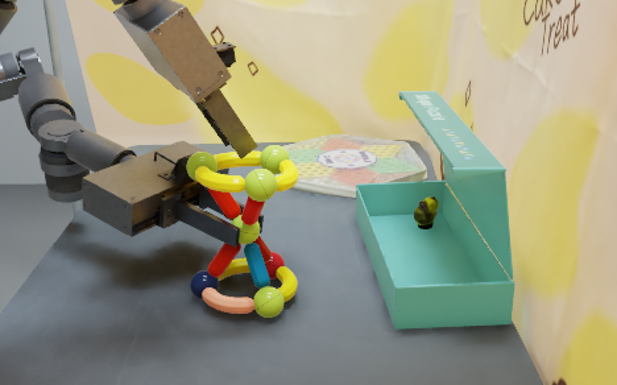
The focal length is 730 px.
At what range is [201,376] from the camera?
28.12 inches

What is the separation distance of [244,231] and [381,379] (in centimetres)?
22.4

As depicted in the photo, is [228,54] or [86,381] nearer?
[86,381]

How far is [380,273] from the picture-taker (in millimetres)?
866

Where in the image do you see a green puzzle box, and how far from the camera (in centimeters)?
(444, 259), 93.4 centimeters

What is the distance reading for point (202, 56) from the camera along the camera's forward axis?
2.271 feet

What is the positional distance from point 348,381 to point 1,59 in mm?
820

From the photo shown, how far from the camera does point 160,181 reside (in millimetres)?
853

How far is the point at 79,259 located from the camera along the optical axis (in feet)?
3.146

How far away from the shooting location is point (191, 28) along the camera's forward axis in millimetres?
679

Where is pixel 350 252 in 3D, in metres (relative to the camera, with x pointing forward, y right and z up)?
(0.962, 0.055, -0.080)

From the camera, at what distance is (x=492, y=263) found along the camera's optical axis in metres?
0.841

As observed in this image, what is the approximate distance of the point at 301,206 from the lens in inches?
43.80

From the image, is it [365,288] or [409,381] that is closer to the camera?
[409,381]

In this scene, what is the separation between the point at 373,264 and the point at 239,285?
171 mm

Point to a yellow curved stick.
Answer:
(207, 174)

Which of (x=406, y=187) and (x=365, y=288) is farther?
(x=406, y=187)

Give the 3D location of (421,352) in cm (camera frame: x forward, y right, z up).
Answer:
(74.5, 11.6, -16.4)

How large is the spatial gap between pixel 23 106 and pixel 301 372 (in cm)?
63.6

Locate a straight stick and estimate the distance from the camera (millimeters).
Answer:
(255,260), 811 millimeters
